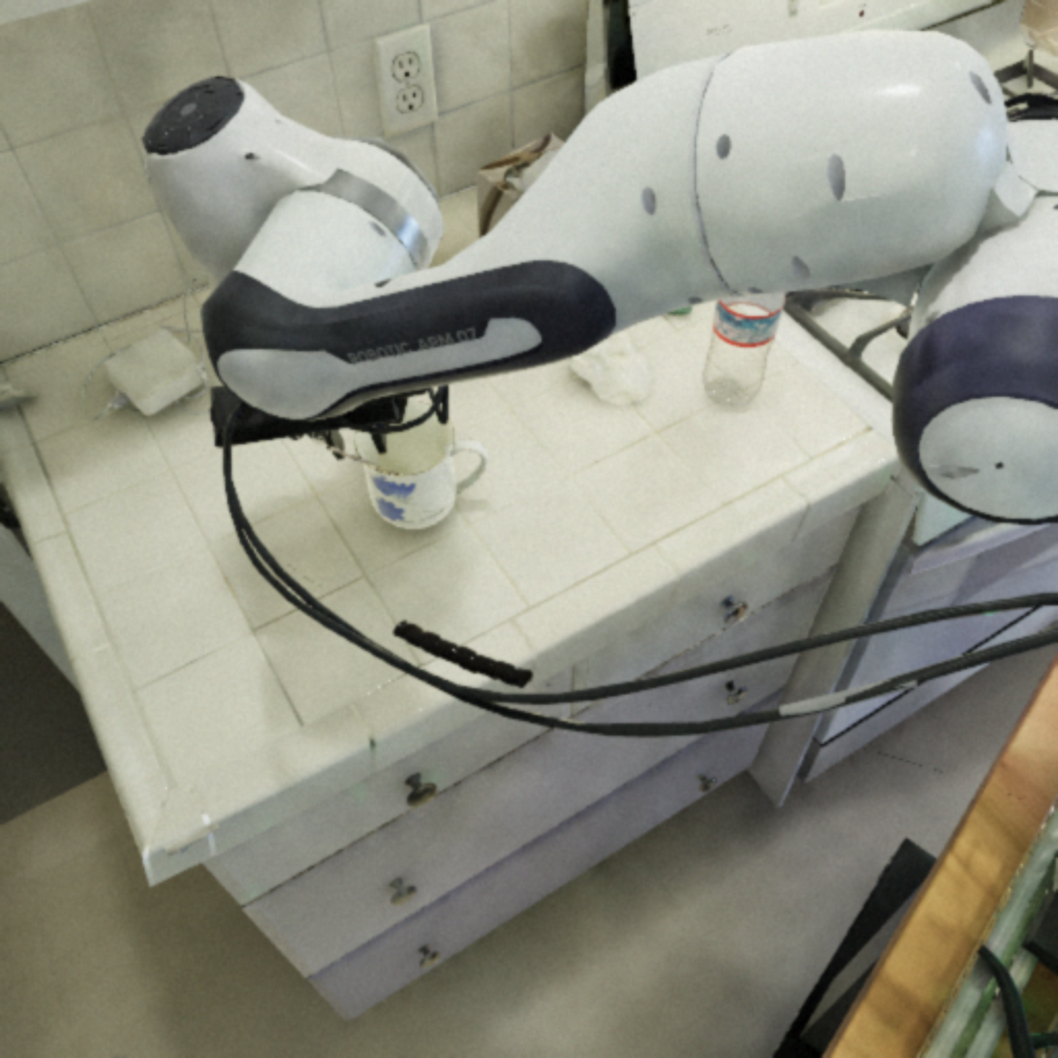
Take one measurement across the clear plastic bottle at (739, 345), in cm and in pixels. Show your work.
Actual size ≈ 5.7 cm
Edges: (711, 340), (769, 351)
Size in the image = √((769 - 711)² + (351 - 340)²) = 59 px
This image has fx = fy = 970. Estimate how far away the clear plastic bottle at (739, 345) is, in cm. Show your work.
Distance from the camera = focal length · actual size / size in the image = 970 · 5.7 / 59 = 93.7 cm
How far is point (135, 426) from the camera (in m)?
1.018
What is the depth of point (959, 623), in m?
1.396
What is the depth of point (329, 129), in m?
1.092
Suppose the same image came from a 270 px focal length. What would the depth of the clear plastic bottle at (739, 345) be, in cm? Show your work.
Distance from the camera = focal length · actual size / size in the image = 270 · 5.7 / 59 = 26.1 cm
